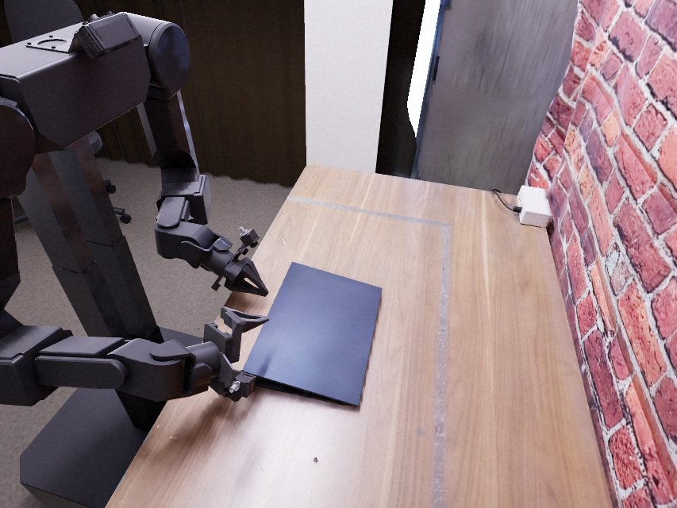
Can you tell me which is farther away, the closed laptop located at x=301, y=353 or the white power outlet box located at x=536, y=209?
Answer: the white power outlet box
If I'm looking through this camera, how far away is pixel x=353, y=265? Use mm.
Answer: 1061 mm
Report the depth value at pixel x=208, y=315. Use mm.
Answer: 2057 mm
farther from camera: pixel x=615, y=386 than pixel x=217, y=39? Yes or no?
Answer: no
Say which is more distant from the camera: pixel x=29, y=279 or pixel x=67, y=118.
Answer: pixel x=29, y=279
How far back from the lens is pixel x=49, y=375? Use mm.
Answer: 655 mm
